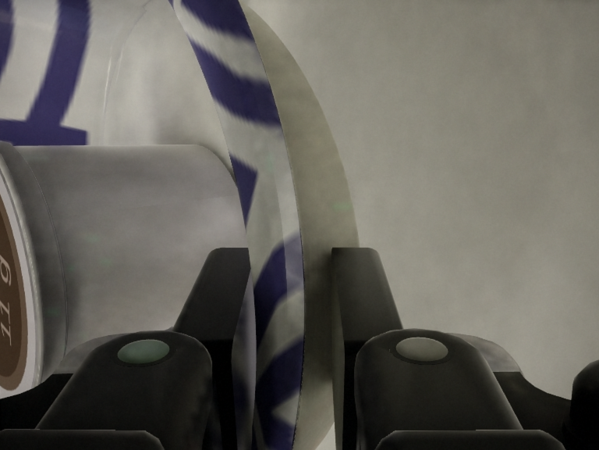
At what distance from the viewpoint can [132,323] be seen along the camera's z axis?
14.1 cm

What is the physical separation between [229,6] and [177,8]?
0.013m

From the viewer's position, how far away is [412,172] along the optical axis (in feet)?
0.906

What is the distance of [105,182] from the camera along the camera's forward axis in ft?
0.453

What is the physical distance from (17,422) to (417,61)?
21.6 cm

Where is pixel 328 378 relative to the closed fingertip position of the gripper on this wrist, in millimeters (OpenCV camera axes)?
(6, 10, 1)

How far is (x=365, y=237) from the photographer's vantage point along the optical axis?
308 millimetres

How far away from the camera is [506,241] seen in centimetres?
24.0

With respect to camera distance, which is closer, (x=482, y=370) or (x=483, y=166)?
(x=482, y=370)

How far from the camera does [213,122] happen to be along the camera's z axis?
6.25 inches

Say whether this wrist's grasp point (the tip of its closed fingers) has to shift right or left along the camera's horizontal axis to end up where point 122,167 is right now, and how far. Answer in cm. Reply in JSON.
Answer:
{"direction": "left", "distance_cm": 3.0}

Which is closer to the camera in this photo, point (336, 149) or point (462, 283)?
point (336, 149)

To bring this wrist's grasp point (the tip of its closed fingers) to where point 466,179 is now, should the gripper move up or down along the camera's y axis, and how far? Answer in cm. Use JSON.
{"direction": "up", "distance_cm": 2.8}

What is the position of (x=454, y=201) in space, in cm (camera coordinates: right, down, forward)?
(5.0, -0.8, 25.9)

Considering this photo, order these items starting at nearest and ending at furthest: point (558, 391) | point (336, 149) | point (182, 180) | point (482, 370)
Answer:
point (482, 370) < point (336, 149) < point (182, 180) < point (558, 391)

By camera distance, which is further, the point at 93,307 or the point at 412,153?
the point at 412,153

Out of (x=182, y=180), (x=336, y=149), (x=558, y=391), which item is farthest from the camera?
(x=558, y=391)

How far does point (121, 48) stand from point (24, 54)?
2.2cm

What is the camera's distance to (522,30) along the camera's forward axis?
22.3cm

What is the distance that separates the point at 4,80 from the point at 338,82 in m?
0.151

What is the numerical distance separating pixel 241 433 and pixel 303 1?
0.262 m

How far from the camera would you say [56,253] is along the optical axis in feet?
0.415

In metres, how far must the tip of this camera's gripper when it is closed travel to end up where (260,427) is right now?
0.026

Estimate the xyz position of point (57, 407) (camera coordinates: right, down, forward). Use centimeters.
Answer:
(-1.9, 1.4, 6.2)

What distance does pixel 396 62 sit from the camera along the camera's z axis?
27.6 cm

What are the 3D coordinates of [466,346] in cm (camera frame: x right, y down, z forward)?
(1.6, 1.1, 7.4)

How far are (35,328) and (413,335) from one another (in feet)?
0.231
